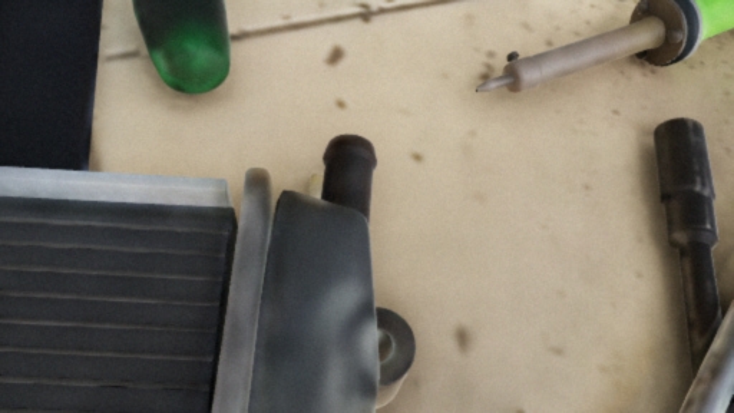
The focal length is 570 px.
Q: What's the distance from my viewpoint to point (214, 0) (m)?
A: Around 0.212m
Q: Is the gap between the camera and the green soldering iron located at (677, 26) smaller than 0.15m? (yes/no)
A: No
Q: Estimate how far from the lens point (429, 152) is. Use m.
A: Around 0.211m
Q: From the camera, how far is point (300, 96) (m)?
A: Around 0.222m
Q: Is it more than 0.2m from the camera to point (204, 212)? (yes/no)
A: No
